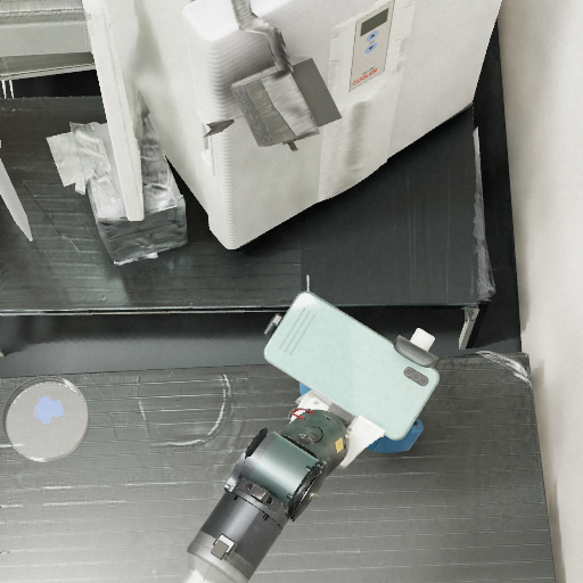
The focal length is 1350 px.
Question: The spot at <473, 497> and the dark grey block seen at <273, 126>: which of them is farther from the lens?
Answer: spot at <473, 497>

Question: Estimate the camera's range to the clear petri dish seen at <51, 408>. Report lengths in centimetres. Leave out the unit.
Answer: 144

Question: What's the camera's distance to the spot at <122, 344>, in centimetres? Leave out the unit.
Answer: 163

